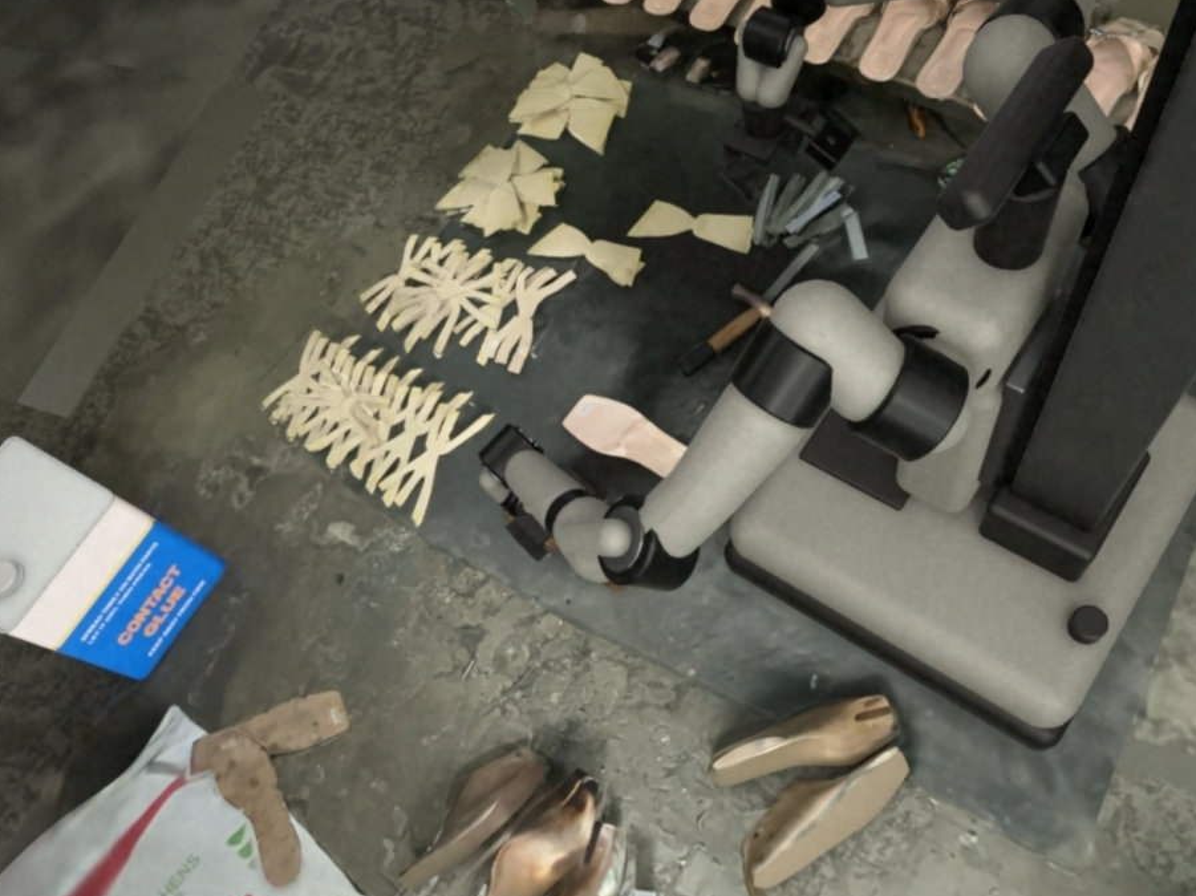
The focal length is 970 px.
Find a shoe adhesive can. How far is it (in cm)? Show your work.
Location: (106, 567)
Edge pixels: (32, 642), (117, 496)
Size in pixels = sqrt((117 - 32)^2 + (642 - 496)^2) = 169 px
Physical size: about 22.0 cm
Distance from the camera = focal length * physical size / size in pixels = 970 * 22.0 / 169 = 126.3 cm
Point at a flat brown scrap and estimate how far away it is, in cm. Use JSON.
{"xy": [320, 717], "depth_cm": 141.4}
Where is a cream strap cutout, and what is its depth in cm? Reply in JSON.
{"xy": [441, 446], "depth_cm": 156.3}
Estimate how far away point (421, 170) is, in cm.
182.0
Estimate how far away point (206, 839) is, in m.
1.357
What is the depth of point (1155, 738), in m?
1.229
